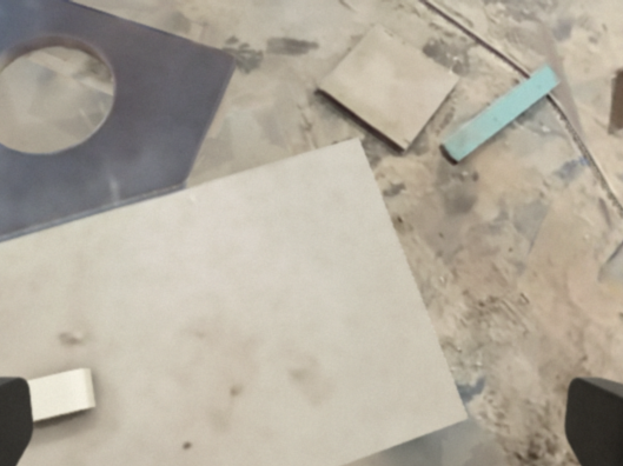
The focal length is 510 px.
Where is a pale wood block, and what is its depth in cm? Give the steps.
Pixel: (60, 390)
Edges: (56, 374), (66, 413)
Span in pixels = √((66 − 56)² + (413 − 374)²) = 40 px
Physical span ≈ 2.3 cm
Distance from the camera = focal length × physical span ÷ span in pixels = 510 × 2.3 ÷ 40 = 29.3 cm
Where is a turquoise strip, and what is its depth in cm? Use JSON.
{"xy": [478, 132], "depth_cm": 88.6}
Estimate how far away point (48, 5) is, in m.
0.400
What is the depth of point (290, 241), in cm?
34.3
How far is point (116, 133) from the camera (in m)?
0.374
